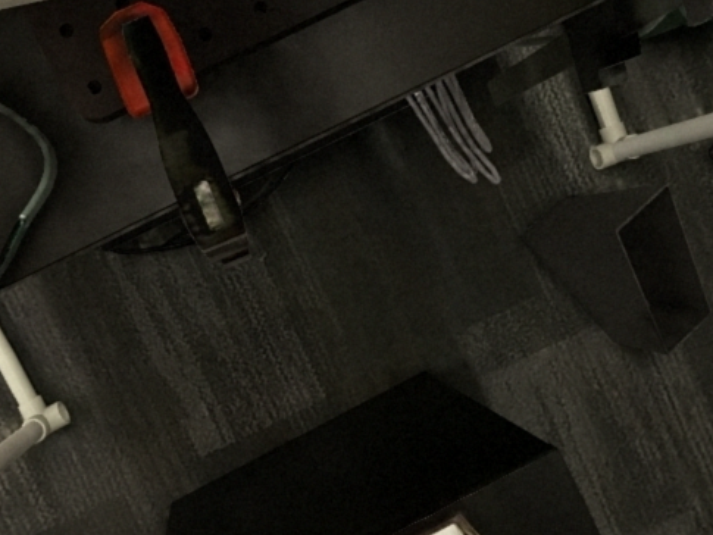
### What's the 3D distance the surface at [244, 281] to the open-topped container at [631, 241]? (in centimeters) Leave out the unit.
62

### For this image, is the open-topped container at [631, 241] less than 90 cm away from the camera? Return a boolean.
False

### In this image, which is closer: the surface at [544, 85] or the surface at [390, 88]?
surface at [390, 88]

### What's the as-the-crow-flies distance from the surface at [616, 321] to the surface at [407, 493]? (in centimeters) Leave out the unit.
56

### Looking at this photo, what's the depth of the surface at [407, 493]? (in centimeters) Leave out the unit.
82

